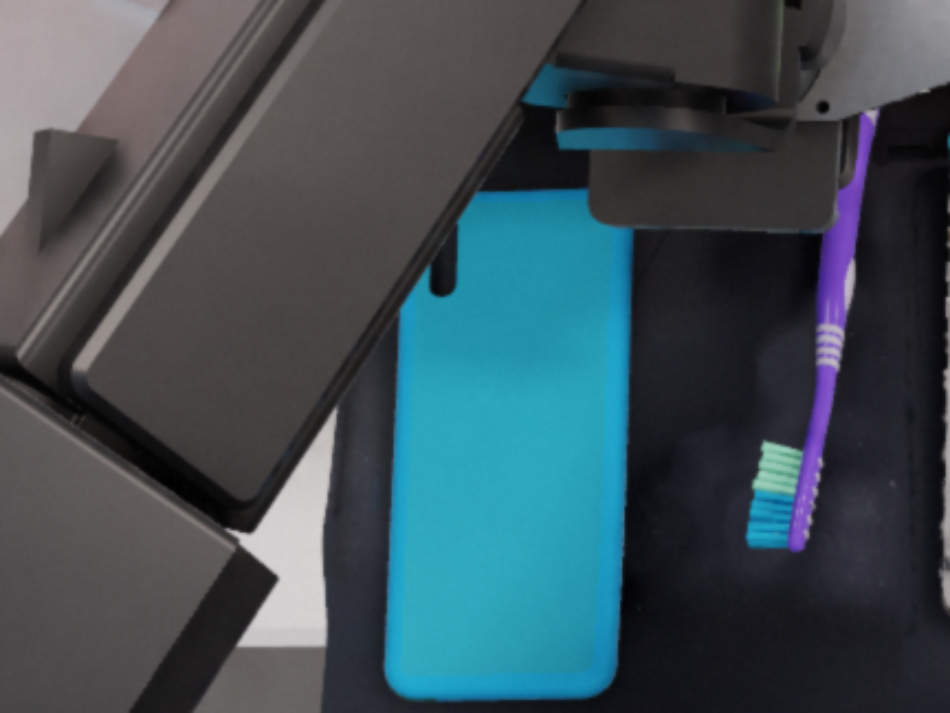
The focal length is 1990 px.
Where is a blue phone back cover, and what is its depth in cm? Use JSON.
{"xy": [537, 284], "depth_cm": 60.8}
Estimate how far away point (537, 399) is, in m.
0.595
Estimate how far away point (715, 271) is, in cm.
60.4
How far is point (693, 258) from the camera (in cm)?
60.7
